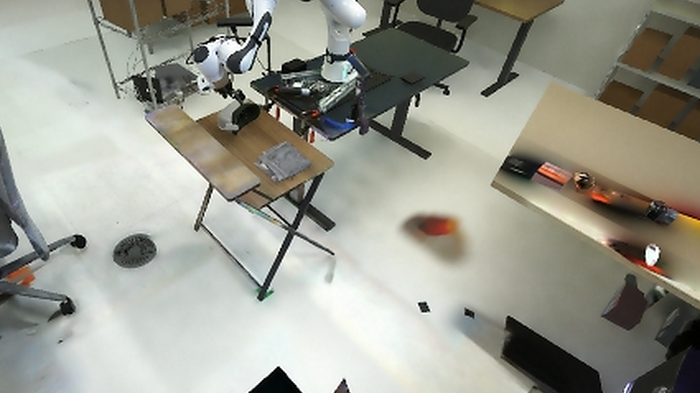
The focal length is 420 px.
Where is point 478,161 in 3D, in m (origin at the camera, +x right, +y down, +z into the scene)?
(0.921, -0.252, 3.116)

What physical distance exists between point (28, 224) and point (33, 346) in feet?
2.052

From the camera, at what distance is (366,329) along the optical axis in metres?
2.075

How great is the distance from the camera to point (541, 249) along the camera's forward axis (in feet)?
8.547

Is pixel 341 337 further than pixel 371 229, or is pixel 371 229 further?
pixel 371 229

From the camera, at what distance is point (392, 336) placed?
2072 millimetres

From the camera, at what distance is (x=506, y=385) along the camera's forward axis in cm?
199.0

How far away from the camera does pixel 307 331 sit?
2.022 metres

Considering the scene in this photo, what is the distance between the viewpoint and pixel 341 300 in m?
2.168

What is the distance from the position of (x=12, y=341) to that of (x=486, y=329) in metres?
2.224

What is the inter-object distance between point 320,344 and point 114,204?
146.6 cm

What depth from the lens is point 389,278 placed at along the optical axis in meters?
2.302

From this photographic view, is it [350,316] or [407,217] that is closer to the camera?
[350,316]

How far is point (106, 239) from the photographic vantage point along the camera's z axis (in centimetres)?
221.1

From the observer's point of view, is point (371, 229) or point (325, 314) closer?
point (325, 314)

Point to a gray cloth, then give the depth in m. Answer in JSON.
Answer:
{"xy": [277, 158], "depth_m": 1.750}

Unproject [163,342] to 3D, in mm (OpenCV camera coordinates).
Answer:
(-856, 673, 1876)

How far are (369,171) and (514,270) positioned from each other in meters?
1.073
